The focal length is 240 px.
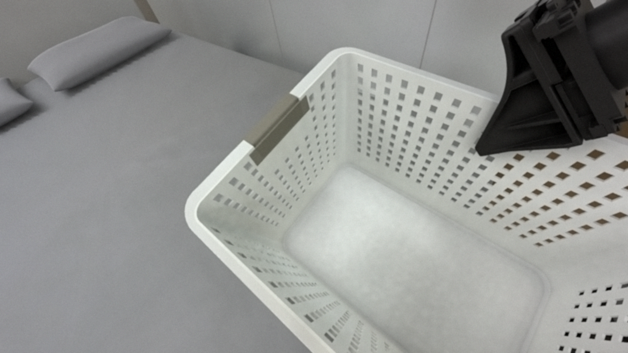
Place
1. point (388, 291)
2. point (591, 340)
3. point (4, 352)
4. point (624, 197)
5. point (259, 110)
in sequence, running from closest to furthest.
point (624, 197)
point (591, 340)
point (388, 291)
point (4, 352)
point (259, 110)

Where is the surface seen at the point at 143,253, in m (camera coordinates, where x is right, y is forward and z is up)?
(-0.416, 0.599, -0.189)

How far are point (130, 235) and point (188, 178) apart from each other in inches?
7.89

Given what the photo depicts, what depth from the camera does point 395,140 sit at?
34.4cm

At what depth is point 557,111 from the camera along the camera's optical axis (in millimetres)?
176

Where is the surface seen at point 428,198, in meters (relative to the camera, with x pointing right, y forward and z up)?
(0.184, 0.394, -0.036)

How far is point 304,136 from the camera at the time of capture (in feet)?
1.026

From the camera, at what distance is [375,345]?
247 millimetres

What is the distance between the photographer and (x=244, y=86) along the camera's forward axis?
0.979 m

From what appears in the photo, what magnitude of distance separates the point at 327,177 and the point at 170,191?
50.5 cm

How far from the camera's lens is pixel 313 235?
0.433 m

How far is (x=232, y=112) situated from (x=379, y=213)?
0.685 metres

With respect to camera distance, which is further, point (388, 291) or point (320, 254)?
point (320, 254)

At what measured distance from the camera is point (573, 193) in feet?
3.763

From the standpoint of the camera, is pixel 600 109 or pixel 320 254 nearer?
pixel 600 109

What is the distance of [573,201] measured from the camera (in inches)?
9.46

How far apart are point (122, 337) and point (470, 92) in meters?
0.720
